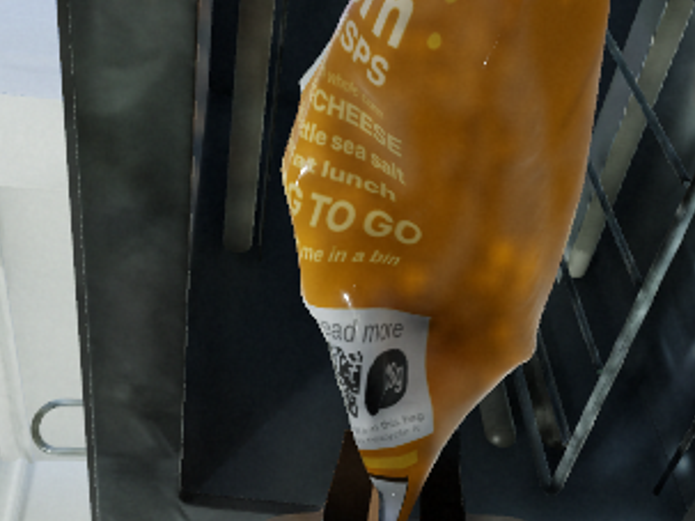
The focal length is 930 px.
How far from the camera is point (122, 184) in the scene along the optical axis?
17.7 cm

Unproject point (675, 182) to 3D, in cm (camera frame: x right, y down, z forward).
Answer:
(10.3, -2.5, 28.5)

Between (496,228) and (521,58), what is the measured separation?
26mm

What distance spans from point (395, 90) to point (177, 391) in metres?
0.124

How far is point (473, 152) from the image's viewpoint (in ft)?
0.370

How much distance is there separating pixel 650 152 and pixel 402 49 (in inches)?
8.57

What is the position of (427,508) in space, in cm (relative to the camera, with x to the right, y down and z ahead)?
(1.3, 3.9, 14.5)

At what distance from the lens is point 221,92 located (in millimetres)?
391

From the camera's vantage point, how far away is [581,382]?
29.6cm

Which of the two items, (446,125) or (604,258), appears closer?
(446,125)

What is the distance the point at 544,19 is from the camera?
0.350ft

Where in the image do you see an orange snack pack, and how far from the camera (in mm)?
[469, 70], 105 mm

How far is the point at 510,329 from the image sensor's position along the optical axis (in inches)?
5.33

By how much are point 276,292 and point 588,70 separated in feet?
0.659

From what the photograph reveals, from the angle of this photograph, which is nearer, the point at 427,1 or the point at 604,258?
the point at 427,1

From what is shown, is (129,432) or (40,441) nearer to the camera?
(129,432)

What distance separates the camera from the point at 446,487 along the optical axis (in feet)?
0.494

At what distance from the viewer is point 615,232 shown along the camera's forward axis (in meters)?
0.214
